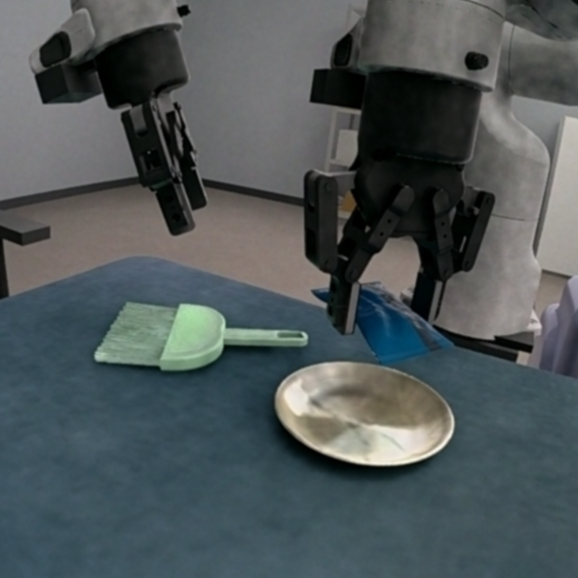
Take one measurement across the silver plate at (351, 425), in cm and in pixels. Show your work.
True size ≈ 13.7 cm
Edge pixels: (274, 396), (453, 431)
Size in the image = √((453 − 274)² + (431 − 396)²) = 182 px
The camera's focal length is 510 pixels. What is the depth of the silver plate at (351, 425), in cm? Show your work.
Depth = focal length × true size / size in the image = 510 × 13.7 / 182 = 38.4 cm
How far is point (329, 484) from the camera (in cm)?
31.0
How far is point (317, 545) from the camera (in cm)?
25.8
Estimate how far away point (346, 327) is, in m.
0.33
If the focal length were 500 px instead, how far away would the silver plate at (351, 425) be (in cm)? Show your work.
Depth = focal length × true size / size in the image = 500 × 13.7 / 182 = 37.6 cm
